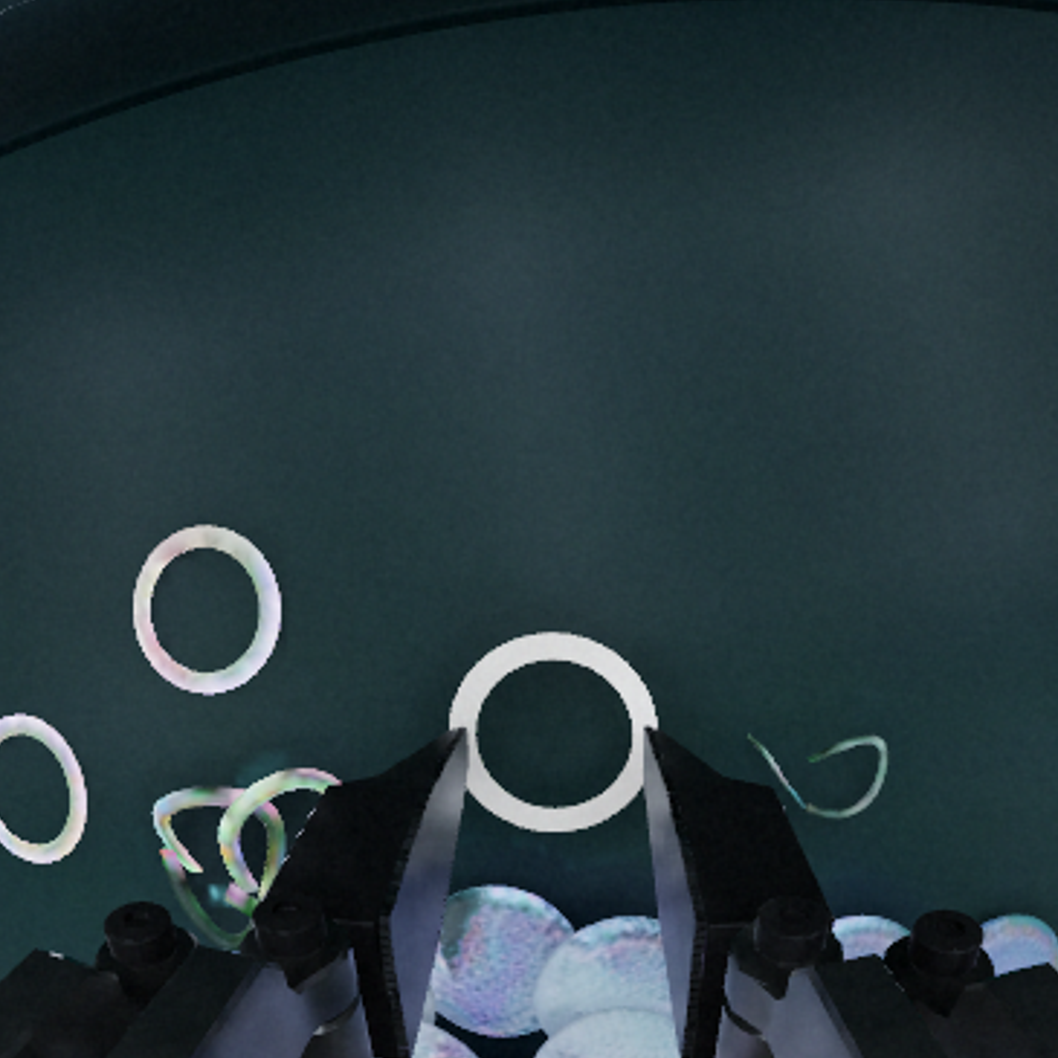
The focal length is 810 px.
The white ring located at (x=531, y=815) is roughly 1.2 in across.
The depth at the white ring located at (x=531, y=815) is 4.9 in.
